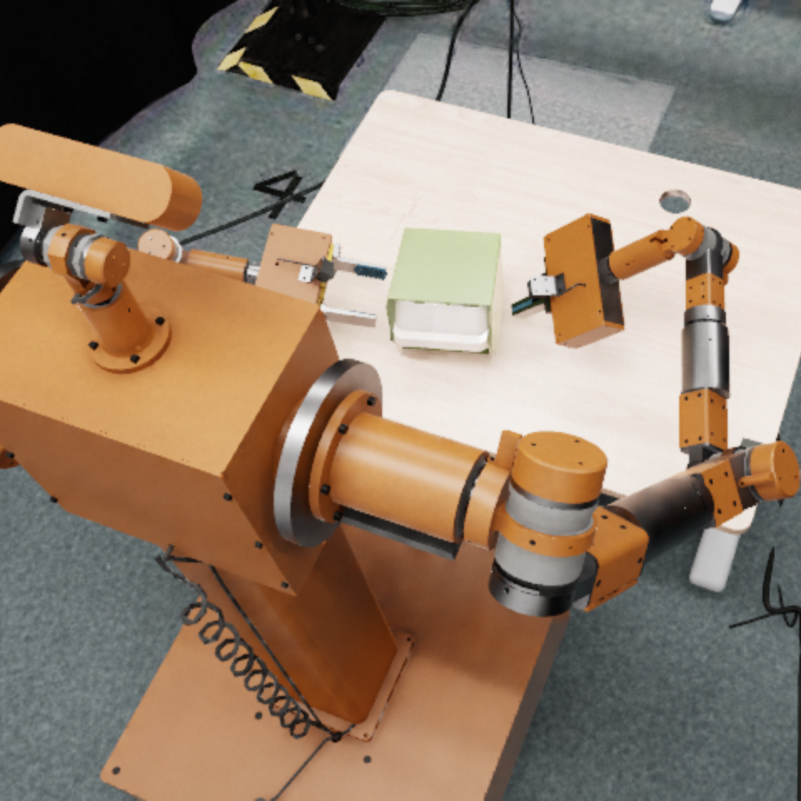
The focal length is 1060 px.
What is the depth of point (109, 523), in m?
1.057
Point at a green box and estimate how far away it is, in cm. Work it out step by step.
Pixel: (428, 301)
Opposite edges: (441, 350), (449, 230)
Size in the image = √((449 - 441)² + (350 - 230)²) = 120 px
True size ≈ 17.2 cm
Distance from the camera = focal length × true size / size in the image = 1060 × 17.2 / 120 = 151.9 cm
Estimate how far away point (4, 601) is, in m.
2.035
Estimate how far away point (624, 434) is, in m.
1.458
